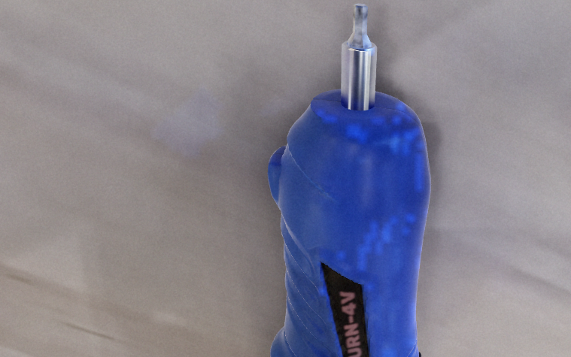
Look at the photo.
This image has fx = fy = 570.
How much distance separates the camera from the spot at pixel 71,146?
1. 0.051m
2. 0.212m
3. 0.104m
Answer: 2. 0.212m
Depth to the spot at pixel 143,77, please.
1. 0.062m
2. 0.035m
3. 0.196m
4. 0.110m
Answer: 3. 0.196m
which is deeper the spot at pixel 334,192 or the spot at pixel 150,126
1. the spot at pixel 334,192
2. the spot at pixel 150,126
Answer: 2. the spot at pixel 150,126
depth from camera for the spot at pixel 90,71
1. 0.198m
2. 0.139m
Answer: 1. 0.198m
Please verify whether the lens is less than 0.1m from the spot at pixel 390,270.
1. No
2. Yes
Answer: 1. No
how far between the spot at pixel 90,71 and the spot at pixel 327,7
1. 0.081m
2. 0.044m
3. 0.152m
4. 0.023m
Answer: 1. 0.081m
depth from camera for the spot at pixel 327,7
1. 0.449m
2. 0.110m
3. 0.281m
4. 0.176m
Answer: 4. 0.176m
